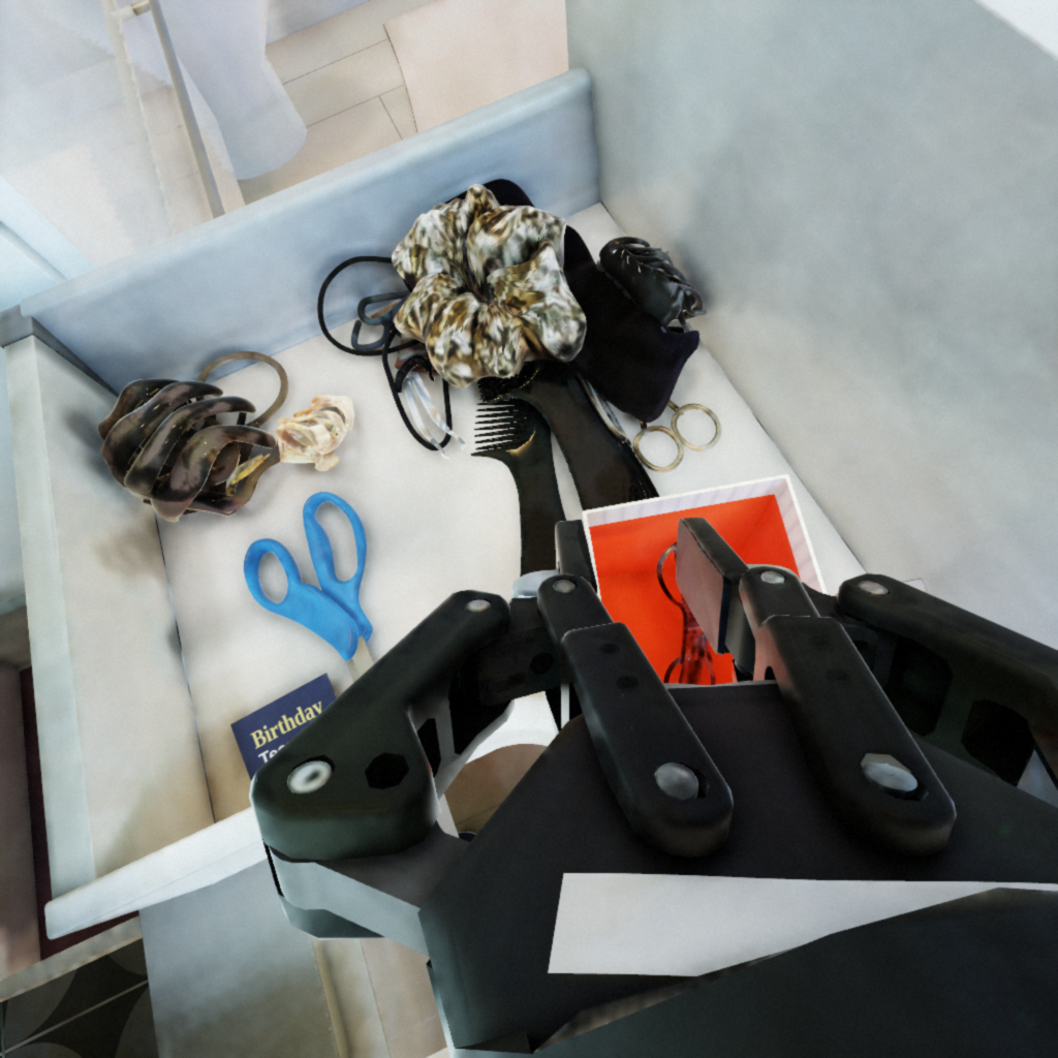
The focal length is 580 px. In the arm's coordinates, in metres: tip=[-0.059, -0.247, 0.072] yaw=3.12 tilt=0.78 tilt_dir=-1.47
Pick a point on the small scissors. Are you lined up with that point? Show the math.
Small scissors: pixel (678, 410)
Going straight down, the gripper lands at: (622, 625)
Gap right in the picture ≈ 0.040 m
Gap up in the picture ≈ 0.114 m
Picture right, in the arm's axes = (cos(yaw), sin(yaw)) = (cos(3.12), sin(3.12)) = (-1.000, 0.022)
Picture up, in the arm's axes = (-sin(yaw), cos(yaw)) = (-0.022, -1.000)
Move = gap right * picture right + gap up * picture up = 0.040 * (-1.000, 0.022) + 0.114 * (-0.022, -1.000) = (-0.043, -0.113) m
Goal = tip + move = (-0.059, -0.247) + (-0.043, -0.113) = (-0.102, -0.360) m
Length of the move = sqrt((-0.043)^2 + (-0.113)^2) = 0.121 m
Lined up (within 0.02 m)? 0.121 >= 0.02, so no
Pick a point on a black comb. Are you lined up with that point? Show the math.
Black comb: pixel (598, 483)
Going straight down, the gripper lands at: (622, 625)
Gap right in the picture ≈ -0.006 m
Gap up in the picture ≈ 0.073 m
Picture right, in the arm's axes = (cos(yaw), sin(yaw)) = (cos(3.12), sin(3.12)) = (-1.000, 0.022)
Picture up, in the arm's axes = (-sin(yaw), cos(yaw)) = (-0.022, -1.000)
Move = gap right * picture right + gap up * picture up = -0.006 * (-1.000, 0.022) + 0.073 * (-0.022, -1.000) = (0.004, -0.073) m
Goal = tip + move = (-0.059, -0.247) + (0.004, -0.073) = (-0.055, -0.320) m
Length of the move = sqrt(0.004^2 + (-0.073)^2) = 0.073 m
Lined up (within 0.02 m)? 0.073 >= 0.02, so no
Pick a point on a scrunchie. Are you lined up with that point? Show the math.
Scrunchie: pixel (514, 269)
Going straight down, the gripper lands at: (622, 625)
Gap right in the picture ≈ -0.039 m
Gap up in the picture ≈ 0.167 m
Picture right, in the arm's axes = (cos(yaw), sin(yaw)) = (cos(3.12), sin(3.12)) = (-1.000, 0.022)
Picture up, in the arm's axes = (-sin(yaw), cos(yaw)) = (-0.022, -1.000)
Move = gap right * picture right + gap up * picture up = -0.039 * (-1.000, 0.022) + 0.167 * (-0.022, -1.000) = (0.035, -0.168) m
Goal = tip + move = (-0.059, -0.247) + (0.035, -0.168) = (-0.024, -0.415) m
Length of the move = sqrt(0.035^2 + (-0.168)^2) = 0.172 m
Lined up (within 0.02 m)? 0.172 >= 0.02, so no
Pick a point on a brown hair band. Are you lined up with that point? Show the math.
Brown hair band: pixel (283, 382)
Going straight down, the gripper lands at: (622, 625)
Gap right in the picture ≈ -0.188 m
Gap up in the picture ≈ 0.159 m
Picture right, in the arm's axes = (cos(yaw), sin(yaw)) = (cos(3.12), sin(3.12)) = (-1.000, 0.022)
Picture up, in the arm's axes = (-sin(yaw), cos(yaw)) = (-0.022, -1.000)
Move = gap right * picture right + gap up * picture up = -0.188 * (-1.000, 0.022) + 0.159 * (-0.022, -1.000) = (0.185, -0.163) m
Goal = tip + move = (-0.059, -0.247) + (0.185, -0.163) = (0.126, -0.410) m
Length of the move = sqrt(0.185^2 + (-0.163)^2) = 0.247 m
Lined up (within 0.02 m)? 0.247 >= 0.02, so no
